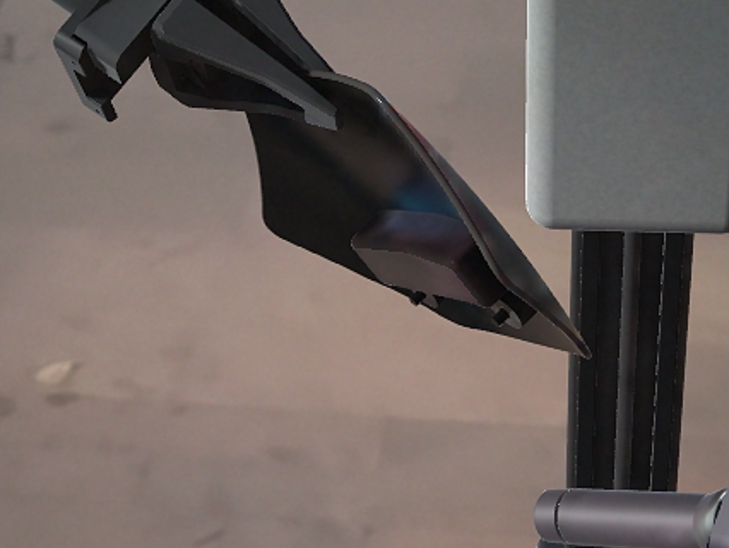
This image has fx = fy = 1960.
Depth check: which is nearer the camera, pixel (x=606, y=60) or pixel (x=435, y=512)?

pixel (x=606, y=60)

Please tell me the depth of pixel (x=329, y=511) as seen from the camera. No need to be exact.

2.4 meters

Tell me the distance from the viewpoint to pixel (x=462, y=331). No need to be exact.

2.7 meters

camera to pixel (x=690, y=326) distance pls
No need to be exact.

2.7 meters

